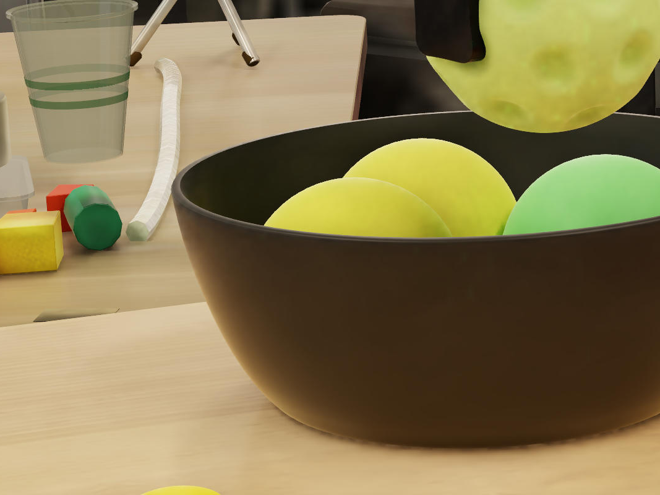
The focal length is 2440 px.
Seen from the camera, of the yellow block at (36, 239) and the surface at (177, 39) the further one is the surface at (177, 39).
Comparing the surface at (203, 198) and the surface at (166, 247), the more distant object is the surface at (166, 247).
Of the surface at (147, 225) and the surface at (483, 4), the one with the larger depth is the surface at (147, 225).
